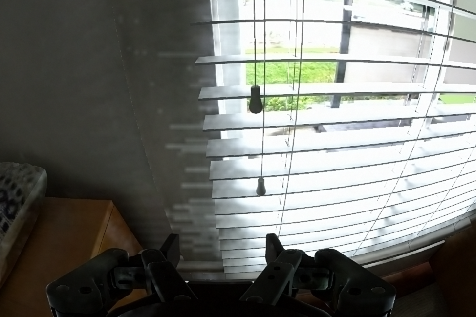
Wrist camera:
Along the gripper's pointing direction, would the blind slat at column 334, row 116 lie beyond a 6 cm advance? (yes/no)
Yes
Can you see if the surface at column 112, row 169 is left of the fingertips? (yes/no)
Yes
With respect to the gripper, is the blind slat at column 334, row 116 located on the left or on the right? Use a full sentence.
In the photo, the blind slat at column 334, row 116 is found to the right of the gripper.
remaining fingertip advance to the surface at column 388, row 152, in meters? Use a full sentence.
The fingertips would come level with the surface at column 388, row 152 after a forward move of 0.208 m.
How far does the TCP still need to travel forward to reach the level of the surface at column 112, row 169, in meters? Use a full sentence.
Depth-wise, along the approach, the surface at column 112, row 169 lies in front of the fingers by 0.341 m.
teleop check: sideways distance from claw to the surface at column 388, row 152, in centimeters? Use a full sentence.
Measured left/right from the fingertips, the surface at column 388, row 152 sits 29.4 cm right.
